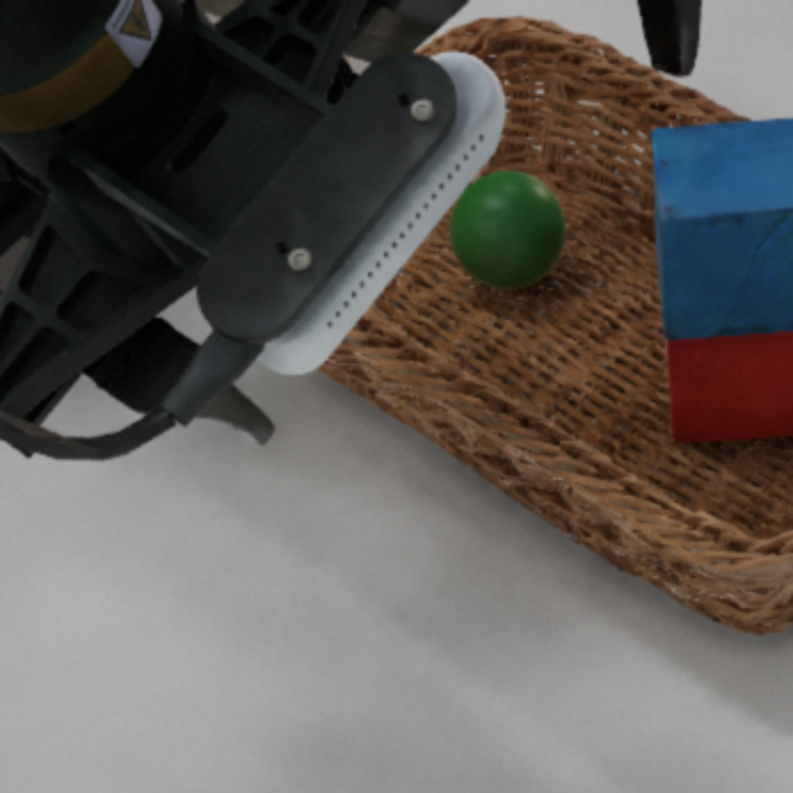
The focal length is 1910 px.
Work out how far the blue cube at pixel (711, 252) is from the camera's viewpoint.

Approximately 602 mm.

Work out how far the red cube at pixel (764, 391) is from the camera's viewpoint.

Approximately 647 mm.

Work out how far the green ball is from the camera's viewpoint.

Approximately 699 mm.

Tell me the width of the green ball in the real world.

My estimate is 43 mm.

